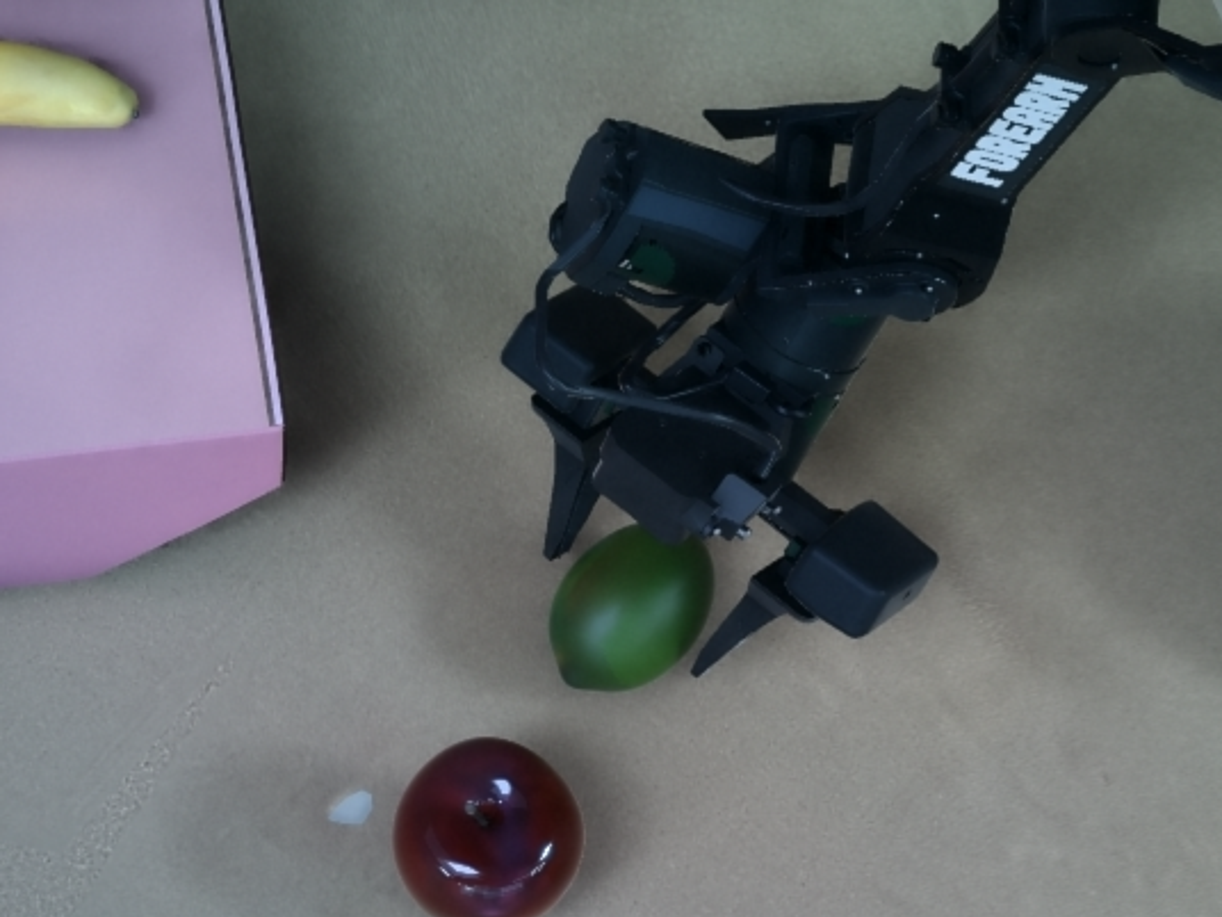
The physical width of the dark red apple comes out to 8 cm.
From the lens, the green lime is about 215 cm away.
The camera sees the dark red apple at a depth of 208 cm.
